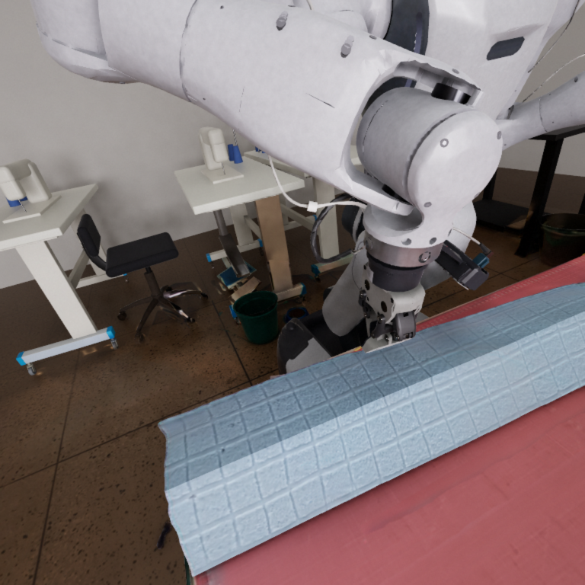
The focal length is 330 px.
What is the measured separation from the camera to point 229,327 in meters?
1.980

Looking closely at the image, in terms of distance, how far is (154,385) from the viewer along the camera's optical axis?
5.411 feet

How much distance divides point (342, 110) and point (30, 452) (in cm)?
183.9

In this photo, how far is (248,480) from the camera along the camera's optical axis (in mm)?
333

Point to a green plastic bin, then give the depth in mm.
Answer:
(247,310), 1889 mm

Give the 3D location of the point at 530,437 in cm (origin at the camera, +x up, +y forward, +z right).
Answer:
(-17.3, 38.8, 28.3)

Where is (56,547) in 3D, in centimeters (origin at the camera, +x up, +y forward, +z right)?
(-83.5, 106.8, -77.3)

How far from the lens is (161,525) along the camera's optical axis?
1.080 metres

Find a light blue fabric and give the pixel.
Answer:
[348,436]

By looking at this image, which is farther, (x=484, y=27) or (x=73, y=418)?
(x=73, y=418)

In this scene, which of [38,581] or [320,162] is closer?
[320,162]

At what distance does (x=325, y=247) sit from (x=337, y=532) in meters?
1.940

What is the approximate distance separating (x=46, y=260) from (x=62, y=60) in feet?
5.584

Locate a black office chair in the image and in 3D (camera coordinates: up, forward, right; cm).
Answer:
(141, 259), at (18.6, 183.2, -85.0)

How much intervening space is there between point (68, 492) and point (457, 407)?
1.464 meters

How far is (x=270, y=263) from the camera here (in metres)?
1.874

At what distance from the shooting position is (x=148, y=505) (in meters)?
1.143

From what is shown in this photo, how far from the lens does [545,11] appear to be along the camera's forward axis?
0.452 metres

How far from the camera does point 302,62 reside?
8.85 inches

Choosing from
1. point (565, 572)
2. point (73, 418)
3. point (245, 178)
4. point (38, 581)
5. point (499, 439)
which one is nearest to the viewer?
point (565, 572)
